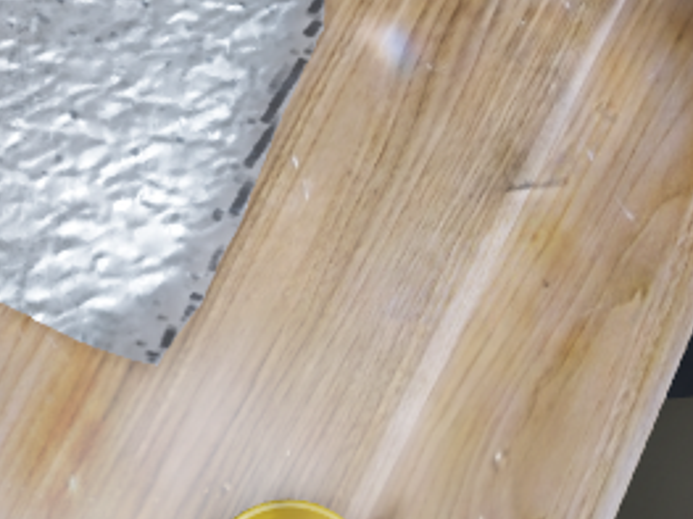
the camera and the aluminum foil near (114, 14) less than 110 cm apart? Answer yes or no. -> yes
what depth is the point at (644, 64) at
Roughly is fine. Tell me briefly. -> The z-distance from the camera to the point at (644, 64) is 62 cm.
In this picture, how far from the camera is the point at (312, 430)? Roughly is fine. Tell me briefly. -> The estimated depth of the point at (312, 430) from the camera is 54 cm.
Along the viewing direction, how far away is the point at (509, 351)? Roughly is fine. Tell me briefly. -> Measured from the camera, the point at (509, 351) is 57 cm away.
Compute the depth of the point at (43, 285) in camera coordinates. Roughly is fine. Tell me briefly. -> From the lens, the point at (43, 285) is about 51 cm away.
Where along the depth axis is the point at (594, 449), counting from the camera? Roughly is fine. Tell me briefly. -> In this image, the depth of the point at (594, 449) is roughly 57 cm.
